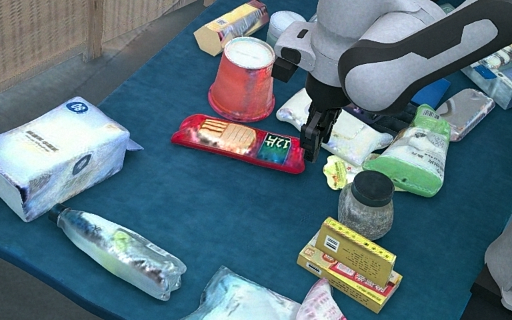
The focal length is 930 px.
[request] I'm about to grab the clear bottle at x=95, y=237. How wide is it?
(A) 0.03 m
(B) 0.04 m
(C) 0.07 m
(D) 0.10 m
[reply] (C)
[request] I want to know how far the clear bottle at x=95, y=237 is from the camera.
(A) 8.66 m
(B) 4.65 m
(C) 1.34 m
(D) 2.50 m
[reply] (C)
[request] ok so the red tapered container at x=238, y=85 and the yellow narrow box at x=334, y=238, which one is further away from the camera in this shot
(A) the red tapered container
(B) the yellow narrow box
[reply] (A)
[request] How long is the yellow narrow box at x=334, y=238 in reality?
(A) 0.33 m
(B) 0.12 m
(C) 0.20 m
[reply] (B)
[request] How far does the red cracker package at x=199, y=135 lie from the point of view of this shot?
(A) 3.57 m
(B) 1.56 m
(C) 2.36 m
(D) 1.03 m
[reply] (B)
